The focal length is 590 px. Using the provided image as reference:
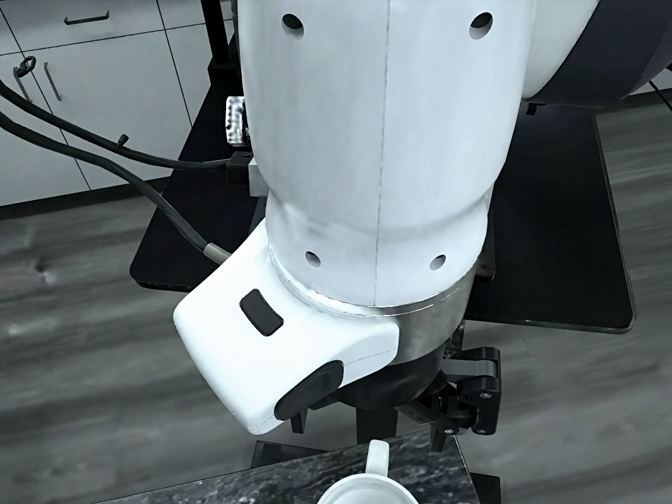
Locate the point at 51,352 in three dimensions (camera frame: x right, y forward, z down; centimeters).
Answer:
(-87.2, 178.9, 30.8)

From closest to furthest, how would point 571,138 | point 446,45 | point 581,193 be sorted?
point 446,45, point 581,193, point 571,138

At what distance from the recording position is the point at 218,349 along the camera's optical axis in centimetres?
22.8

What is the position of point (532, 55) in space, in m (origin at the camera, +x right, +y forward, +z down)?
(0.074, 0.226, -0.074)

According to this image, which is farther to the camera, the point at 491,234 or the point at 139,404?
the point at 139,404

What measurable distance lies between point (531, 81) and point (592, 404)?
5.292 feet

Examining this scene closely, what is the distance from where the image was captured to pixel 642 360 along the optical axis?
172.8 centimetres

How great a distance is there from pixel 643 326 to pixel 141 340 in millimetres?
1517

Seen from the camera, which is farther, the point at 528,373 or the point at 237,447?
the point at 528,373

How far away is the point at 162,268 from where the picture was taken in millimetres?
735

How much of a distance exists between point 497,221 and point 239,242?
332 millimetres

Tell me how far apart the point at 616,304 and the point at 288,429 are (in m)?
1.13

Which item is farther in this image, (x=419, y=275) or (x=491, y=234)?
(x=491, y=234)

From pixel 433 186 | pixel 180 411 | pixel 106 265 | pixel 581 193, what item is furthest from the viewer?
pixel 106 265

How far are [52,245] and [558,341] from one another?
170.7cm

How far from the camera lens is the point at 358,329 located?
0.22 metres

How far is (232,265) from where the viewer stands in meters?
0.25

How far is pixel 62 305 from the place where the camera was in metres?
1.90

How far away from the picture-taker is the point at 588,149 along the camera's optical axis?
2.755 ft

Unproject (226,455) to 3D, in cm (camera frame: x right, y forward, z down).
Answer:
(-29.4, 157.8, 54.4)

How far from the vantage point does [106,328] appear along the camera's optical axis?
72.40 inches

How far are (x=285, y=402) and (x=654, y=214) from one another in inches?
85.47

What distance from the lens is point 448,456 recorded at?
586 millimetres
